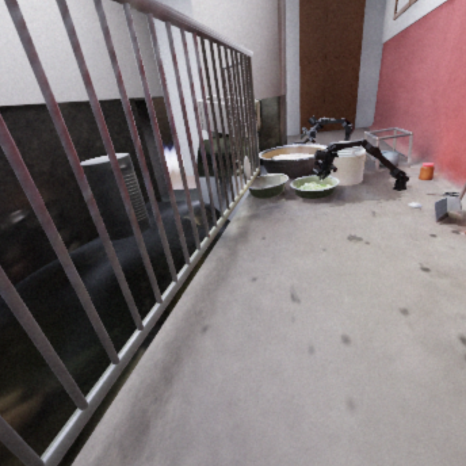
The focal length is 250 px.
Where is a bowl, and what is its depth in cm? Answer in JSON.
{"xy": [306, 191], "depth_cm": 175.3}
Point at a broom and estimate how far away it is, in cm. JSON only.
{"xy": [453, 205], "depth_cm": 129.5}
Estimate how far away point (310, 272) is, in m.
1.10
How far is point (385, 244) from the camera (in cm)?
120.2
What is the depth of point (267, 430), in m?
0.61
